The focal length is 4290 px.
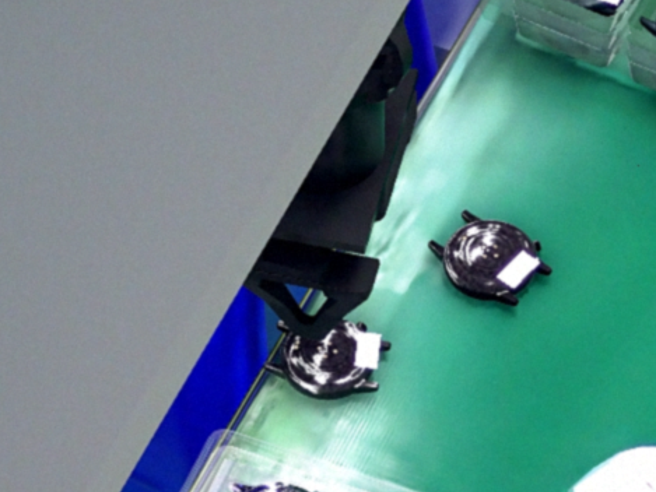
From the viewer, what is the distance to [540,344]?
202.2 centimetres

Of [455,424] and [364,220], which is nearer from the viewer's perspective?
[364,220]

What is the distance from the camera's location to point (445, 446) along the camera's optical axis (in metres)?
1.99

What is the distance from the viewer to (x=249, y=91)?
1.12 meters

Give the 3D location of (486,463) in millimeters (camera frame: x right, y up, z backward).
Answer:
(73, -100, -1981)

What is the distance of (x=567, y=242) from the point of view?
2.06 meters

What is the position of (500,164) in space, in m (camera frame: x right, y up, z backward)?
(0.084, 0.040, -2.089)

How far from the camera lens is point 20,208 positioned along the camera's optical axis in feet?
3.61

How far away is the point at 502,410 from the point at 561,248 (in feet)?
0.33

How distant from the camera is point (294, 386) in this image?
2.00 meters

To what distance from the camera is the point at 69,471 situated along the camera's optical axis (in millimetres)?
1048

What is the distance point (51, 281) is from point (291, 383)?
3.020 ft

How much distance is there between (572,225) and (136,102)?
96.0cm

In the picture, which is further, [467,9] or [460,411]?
[467,9]

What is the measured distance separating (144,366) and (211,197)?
5.6 cm

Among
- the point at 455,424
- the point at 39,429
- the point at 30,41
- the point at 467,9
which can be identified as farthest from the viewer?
the point at 467,9

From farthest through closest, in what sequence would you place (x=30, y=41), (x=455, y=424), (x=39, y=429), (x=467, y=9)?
(x=467, y=9) > (x=455, y=424) > (x=30, y=41) > (x=39, y=429)

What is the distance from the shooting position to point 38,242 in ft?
3.58

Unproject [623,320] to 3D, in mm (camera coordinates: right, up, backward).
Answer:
(139, -35, -2030)

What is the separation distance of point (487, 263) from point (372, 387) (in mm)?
89

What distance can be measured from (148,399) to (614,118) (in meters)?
1.06

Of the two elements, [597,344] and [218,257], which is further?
[597,344]

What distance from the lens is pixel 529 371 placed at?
2.01m
